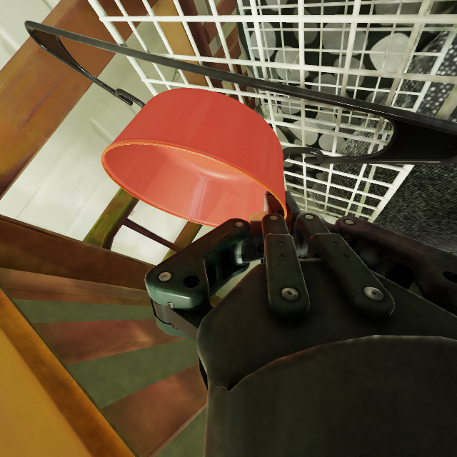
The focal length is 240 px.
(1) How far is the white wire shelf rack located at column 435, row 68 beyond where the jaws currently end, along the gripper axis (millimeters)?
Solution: Approximately 193 millimeters
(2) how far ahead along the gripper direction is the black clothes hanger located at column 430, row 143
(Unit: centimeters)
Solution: Approximately 0.7 centimeters
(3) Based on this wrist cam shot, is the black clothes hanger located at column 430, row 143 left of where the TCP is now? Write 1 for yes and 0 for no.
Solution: 0
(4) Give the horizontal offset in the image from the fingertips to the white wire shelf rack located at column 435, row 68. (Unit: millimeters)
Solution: 213 millimeters to the right
